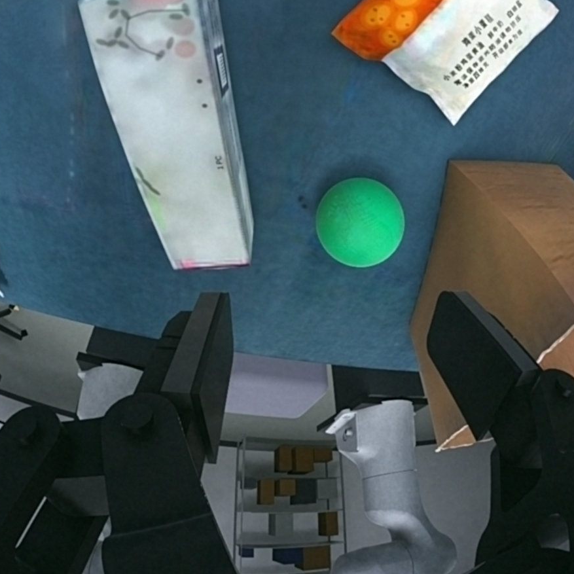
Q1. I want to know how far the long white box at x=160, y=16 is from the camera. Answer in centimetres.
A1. 10.0 cm

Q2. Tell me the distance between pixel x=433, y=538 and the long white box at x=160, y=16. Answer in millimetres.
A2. 729 mm

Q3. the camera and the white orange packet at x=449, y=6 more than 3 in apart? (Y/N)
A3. Y

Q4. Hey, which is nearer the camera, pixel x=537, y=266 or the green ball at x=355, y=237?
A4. Pixel x=537, y=266

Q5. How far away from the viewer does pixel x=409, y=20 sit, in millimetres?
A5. 118 mm

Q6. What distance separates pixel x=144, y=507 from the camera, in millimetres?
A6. 28 mm

